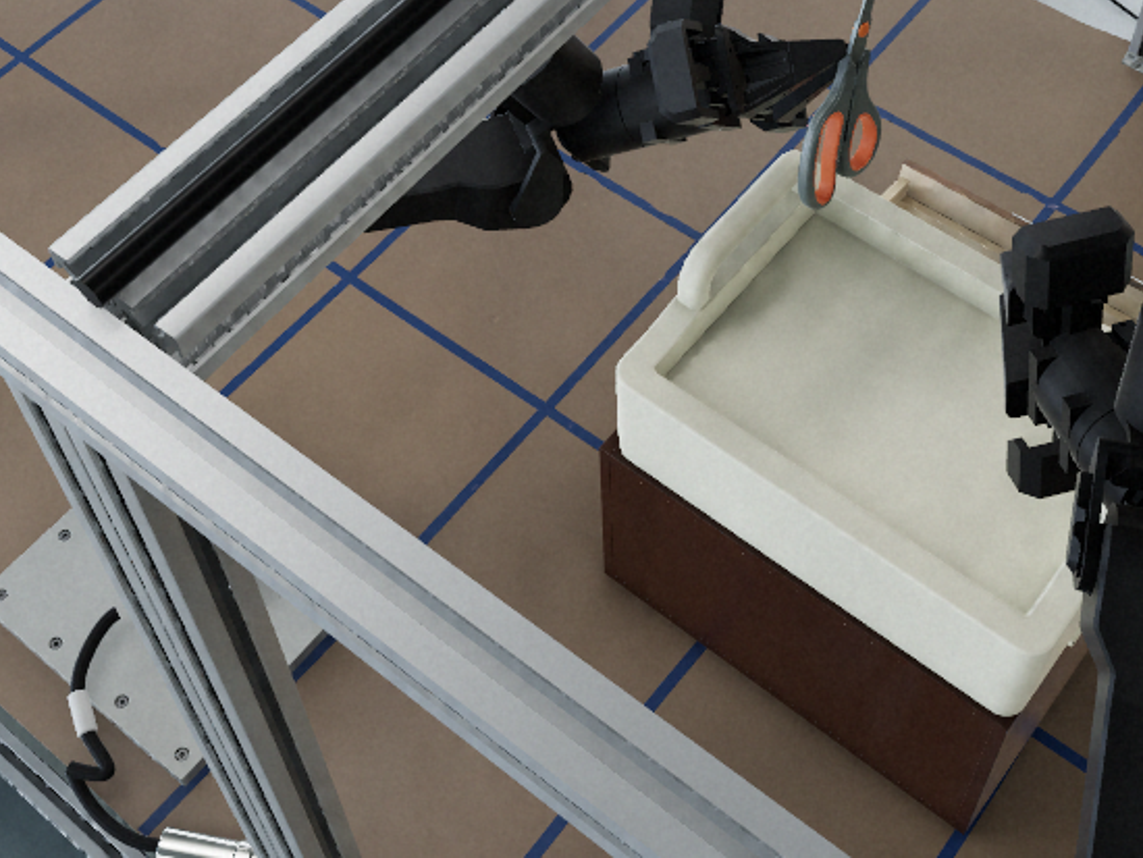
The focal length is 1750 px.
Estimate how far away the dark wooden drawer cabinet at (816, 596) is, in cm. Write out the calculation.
Actual size ~ 36.1 cm
Edges: (598, 450), (1028, 738)
Size in the image = sqrt((1028 - 598)**2 + (738 - 450)**2) = 518 px
Distance = focal length * actual size / size in the image = 1750 * 36.1 / 518 = 122.0 cm
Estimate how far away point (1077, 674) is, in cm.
139.5
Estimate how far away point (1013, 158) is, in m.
1.730
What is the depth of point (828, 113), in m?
1.091
